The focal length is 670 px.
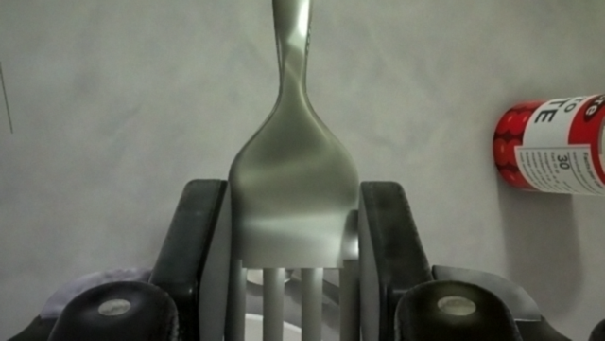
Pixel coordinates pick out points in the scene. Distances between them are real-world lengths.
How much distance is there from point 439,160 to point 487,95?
0.051 metres

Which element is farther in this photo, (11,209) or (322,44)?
(322,44)

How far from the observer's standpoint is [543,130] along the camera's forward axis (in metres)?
0.359

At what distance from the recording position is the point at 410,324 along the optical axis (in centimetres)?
6.5

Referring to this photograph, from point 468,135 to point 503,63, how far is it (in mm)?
50

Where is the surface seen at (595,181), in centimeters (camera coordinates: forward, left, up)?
(33.3, -14.6, -0.5)

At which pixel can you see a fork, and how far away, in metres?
(279, 231), 0.115 metres

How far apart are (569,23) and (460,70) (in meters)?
0.086

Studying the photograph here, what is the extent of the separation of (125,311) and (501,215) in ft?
1.189

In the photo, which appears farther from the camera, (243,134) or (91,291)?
(243,134)

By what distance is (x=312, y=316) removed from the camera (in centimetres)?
10.6

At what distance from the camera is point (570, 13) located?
0.418 meters

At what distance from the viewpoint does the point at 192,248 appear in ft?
0.281

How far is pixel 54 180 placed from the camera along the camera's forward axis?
1.025ft

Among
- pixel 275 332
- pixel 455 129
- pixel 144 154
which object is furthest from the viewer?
pixel 455 129

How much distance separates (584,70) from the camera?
16.64 inches

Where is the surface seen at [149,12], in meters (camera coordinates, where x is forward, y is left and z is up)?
(0.326, 0.075, 0.077)

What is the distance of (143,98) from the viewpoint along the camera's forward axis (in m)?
0.326
